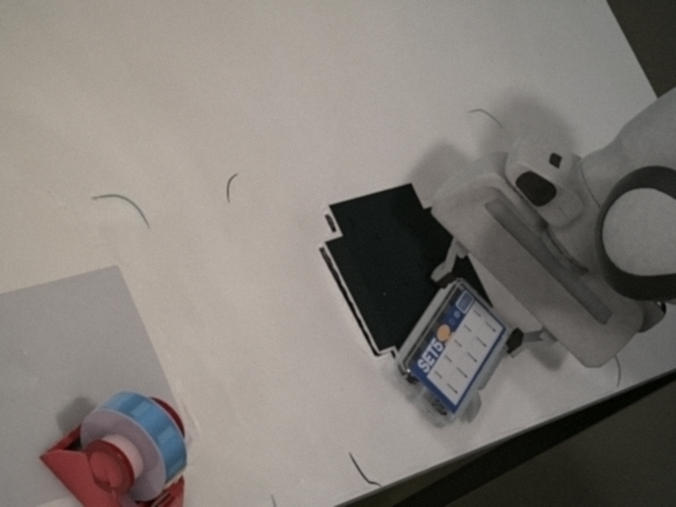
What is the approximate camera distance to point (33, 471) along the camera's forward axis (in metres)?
1.410

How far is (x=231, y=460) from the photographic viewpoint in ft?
4.975

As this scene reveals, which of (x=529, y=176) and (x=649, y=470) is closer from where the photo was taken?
(x=529, y=176)

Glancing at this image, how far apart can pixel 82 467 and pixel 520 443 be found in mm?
886

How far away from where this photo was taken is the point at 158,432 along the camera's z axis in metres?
1.384

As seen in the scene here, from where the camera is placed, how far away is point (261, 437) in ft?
5.061

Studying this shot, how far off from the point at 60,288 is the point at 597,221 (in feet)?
1.313

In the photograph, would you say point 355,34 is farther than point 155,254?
Yes

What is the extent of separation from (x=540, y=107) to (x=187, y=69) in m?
0.400

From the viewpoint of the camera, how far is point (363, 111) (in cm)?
176.6

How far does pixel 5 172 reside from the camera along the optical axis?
4.951ft

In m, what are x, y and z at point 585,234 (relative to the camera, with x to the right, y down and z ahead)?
(0.197, -0.015, 1.615)

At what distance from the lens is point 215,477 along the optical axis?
1501 millimetres

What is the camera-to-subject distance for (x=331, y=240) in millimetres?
1674

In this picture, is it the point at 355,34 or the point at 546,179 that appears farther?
the point at 355,34

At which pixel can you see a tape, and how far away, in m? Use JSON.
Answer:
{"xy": [143, 457], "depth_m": 1.392}

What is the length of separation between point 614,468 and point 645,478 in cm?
5.8

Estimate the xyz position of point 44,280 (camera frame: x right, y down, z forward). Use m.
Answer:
(-0.215, 0.020, 1.487)
